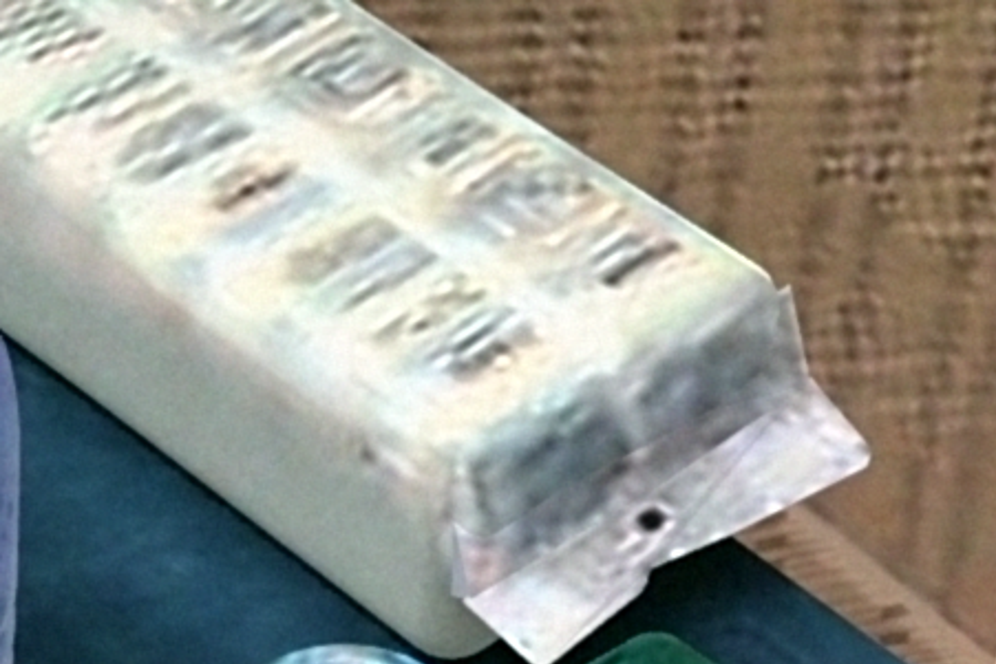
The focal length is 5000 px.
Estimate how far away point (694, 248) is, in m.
1.179
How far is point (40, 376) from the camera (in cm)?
121.7
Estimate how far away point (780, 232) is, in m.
1.920
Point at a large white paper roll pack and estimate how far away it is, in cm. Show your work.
Location: (321, 334)
Opposite edges: (249, 516), (514, 108)
Size in pixels = √((514 − 249)² + (516 − 108)²) = 487 px
True size ≈ 12.1 cm
Depth = focal length × true size ÷ size in pixels = 5000 × 12.1 ÷ 487 = 124.2 cm
